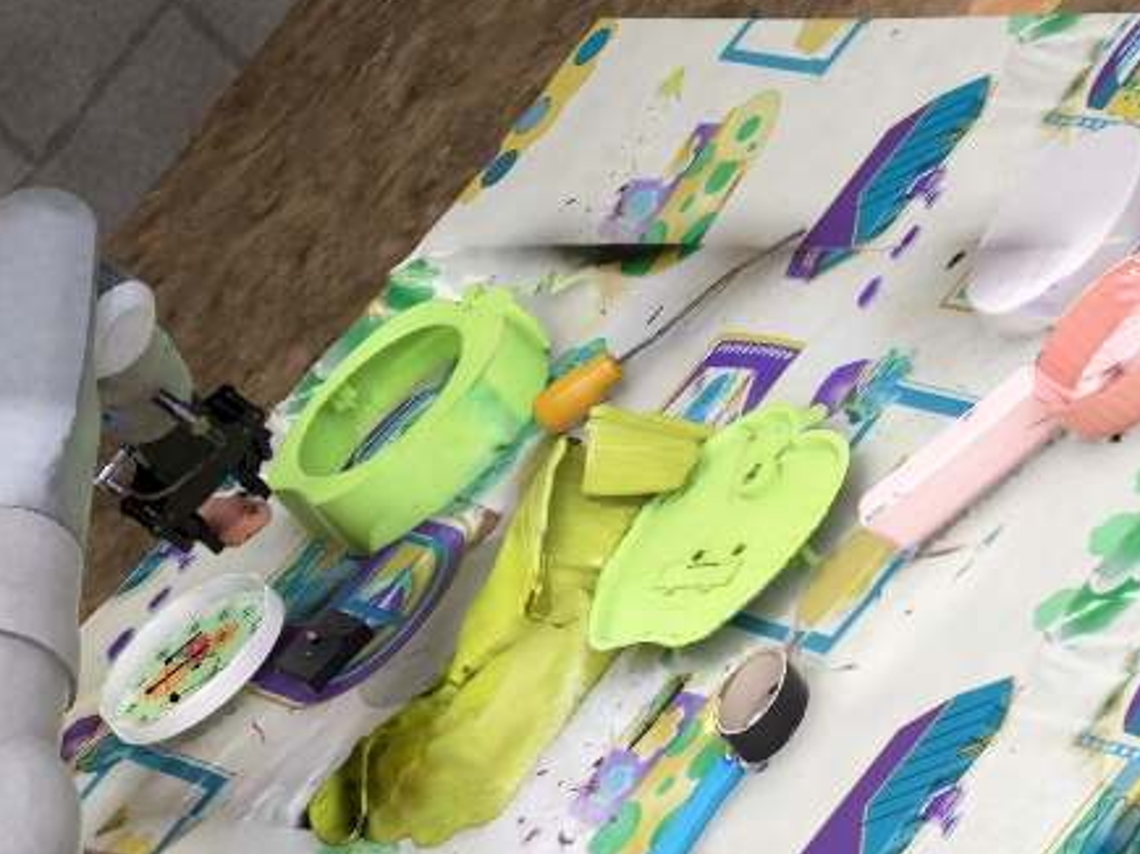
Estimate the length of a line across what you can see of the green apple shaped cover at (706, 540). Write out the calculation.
Actual span ≈ 16.8 cm
Edges: (587, 624), (848, 442)
Span in pixels = √((848 - 587)² + (624 - 442)²) = 318 px
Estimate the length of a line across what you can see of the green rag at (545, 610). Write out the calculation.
Actual span ≈ 27.3 cm
Edges: (382, 845), (679, 419)
Span in pixels = √((679 - 382)² + (845 - 419)²) = 519 px
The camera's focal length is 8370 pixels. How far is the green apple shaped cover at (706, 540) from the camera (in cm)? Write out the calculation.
Depth = focal length × actual span / span in pixels = 8370 × 16.8 / 318 = 442.2 cm
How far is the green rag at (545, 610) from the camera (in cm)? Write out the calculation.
Depth = focal length × actual span / span in pixels = 8370 × 27.3 / 519 = 440.3 cm
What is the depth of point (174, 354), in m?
4.341
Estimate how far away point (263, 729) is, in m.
4.606
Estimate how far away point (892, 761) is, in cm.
406.8
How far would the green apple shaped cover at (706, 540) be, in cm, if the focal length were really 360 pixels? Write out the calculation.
Depth = focal length × actual span / span in pixels = 360 × 16.8 / 318 = 19.0 cm
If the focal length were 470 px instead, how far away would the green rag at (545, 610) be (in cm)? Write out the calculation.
Depth = focal length × actual span / span in pixels = 470 × 27.3 / 519 = 24.7 cm
